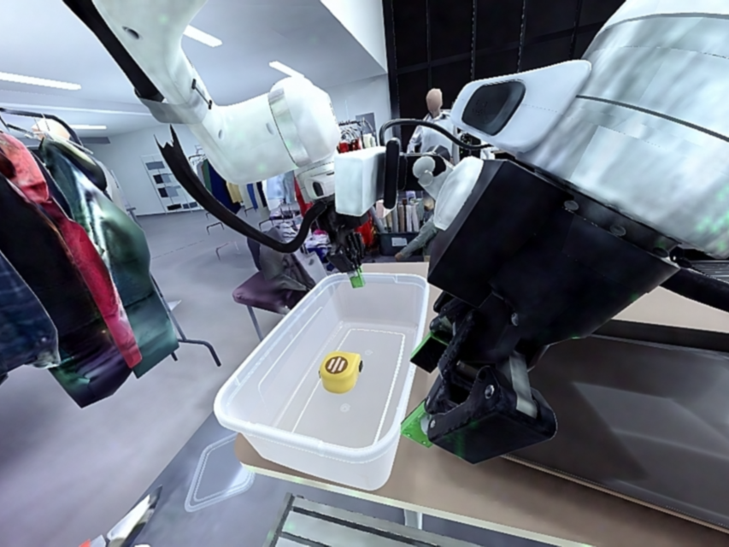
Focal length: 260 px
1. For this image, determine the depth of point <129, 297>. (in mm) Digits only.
1131
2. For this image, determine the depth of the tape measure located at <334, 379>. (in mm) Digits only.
382
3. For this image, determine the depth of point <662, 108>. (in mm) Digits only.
77
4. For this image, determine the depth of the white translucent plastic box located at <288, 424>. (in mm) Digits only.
367
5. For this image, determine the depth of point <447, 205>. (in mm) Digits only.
122
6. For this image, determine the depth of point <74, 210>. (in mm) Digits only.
993
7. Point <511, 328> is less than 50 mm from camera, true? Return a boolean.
false
